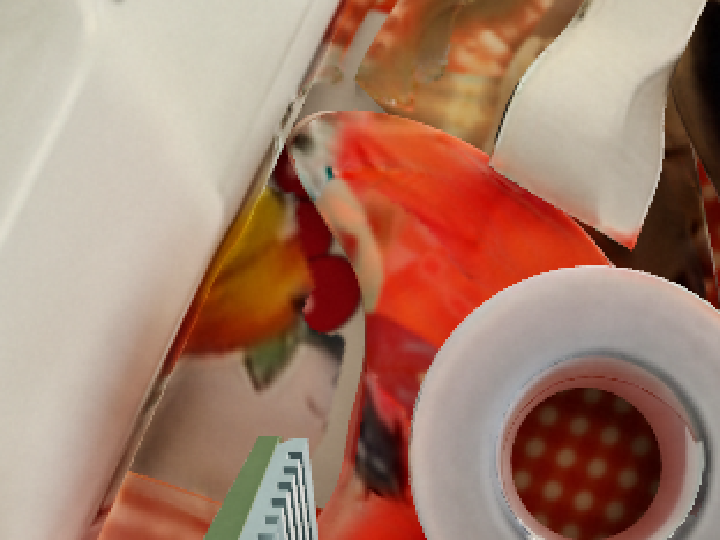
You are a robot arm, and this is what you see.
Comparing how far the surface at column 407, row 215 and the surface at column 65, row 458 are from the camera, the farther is the surface at column 407, row 215.
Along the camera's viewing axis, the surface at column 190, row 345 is two hundred twenty-eight millimetres out.
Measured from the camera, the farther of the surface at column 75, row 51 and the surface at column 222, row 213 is the surface at column 222, row 213.
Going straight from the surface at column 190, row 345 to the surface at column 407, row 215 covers fifty-six millimetres.
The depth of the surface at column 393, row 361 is two hundred twelve millimetres.
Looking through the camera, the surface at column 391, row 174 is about two hundred twenty-two millimetres away.
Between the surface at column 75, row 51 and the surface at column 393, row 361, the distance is eighty-seven millimetres.
